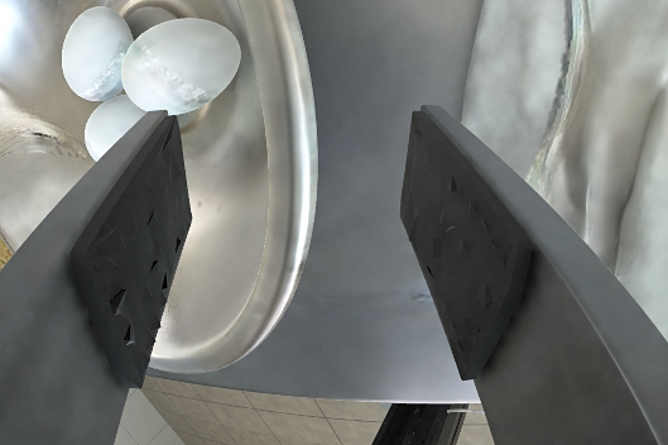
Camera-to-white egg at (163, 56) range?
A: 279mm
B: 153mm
B

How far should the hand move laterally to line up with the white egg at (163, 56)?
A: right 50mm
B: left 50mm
B

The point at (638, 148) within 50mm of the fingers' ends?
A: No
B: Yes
A

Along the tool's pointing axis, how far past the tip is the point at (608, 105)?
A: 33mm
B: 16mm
A

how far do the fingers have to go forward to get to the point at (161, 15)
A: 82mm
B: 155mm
B

